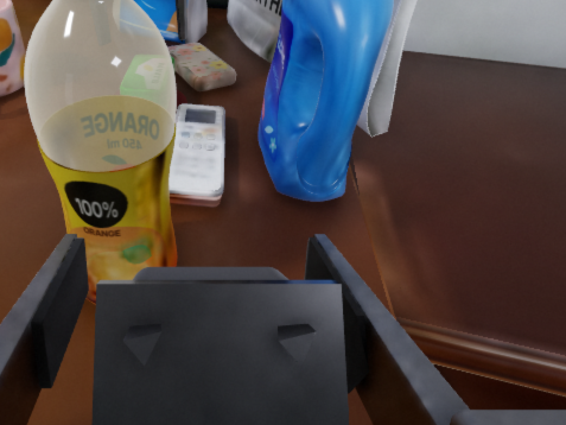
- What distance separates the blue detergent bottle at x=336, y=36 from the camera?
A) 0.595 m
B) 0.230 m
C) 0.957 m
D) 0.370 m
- B
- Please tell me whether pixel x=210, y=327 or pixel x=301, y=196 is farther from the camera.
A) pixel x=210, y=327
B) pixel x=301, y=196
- B
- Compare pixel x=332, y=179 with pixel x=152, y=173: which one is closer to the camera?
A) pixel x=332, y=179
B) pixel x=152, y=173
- B
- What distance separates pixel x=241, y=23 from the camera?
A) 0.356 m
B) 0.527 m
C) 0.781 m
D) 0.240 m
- B
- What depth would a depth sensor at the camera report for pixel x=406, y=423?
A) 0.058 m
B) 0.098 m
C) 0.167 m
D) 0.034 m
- B
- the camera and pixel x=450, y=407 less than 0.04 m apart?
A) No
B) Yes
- A
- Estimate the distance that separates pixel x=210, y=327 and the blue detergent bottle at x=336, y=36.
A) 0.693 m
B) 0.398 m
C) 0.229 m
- C
